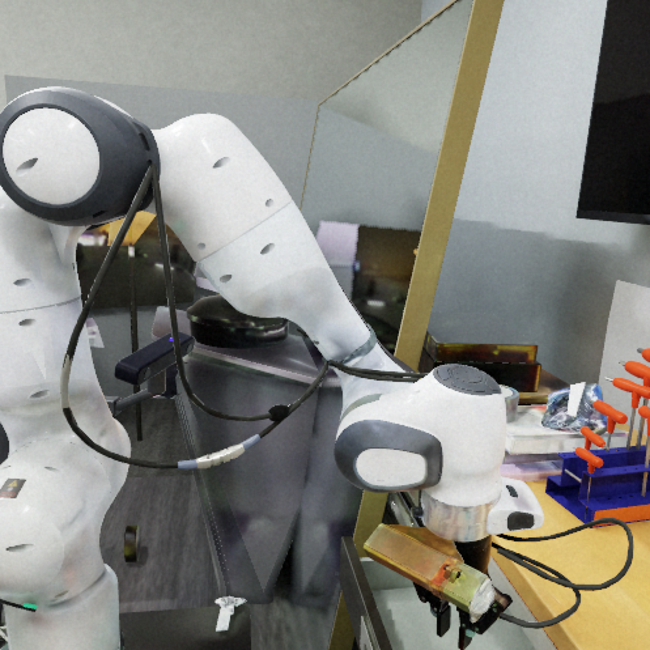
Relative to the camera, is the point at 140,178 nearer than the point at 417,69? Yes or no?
yes
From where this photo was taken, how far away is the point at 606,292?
The depth is 205 cm.
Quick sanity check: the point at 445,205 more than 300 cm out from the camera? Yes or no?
no
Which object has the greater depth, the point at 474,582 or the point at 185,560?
It's the point at 185,560.
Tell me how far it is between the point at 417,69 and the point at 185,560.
About 194 cm.
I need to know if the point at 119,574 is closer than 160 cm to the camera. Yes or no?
no
